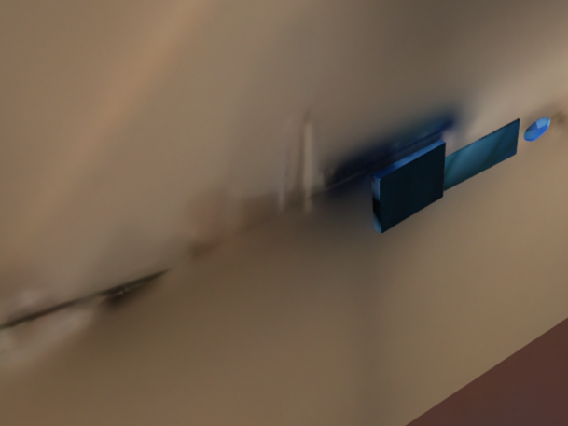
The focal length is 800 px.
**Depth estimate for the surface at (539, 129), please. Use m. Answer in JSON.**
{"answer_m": 1.47}

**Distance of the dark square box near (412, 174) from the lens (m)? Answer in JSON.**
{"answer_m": 1.32}

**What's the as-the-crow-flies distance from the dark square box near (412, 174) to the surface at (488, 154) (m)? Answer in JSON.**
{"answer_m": 0.20}

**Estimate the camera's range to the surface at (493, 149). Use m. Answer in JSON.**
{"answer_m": 1.43}

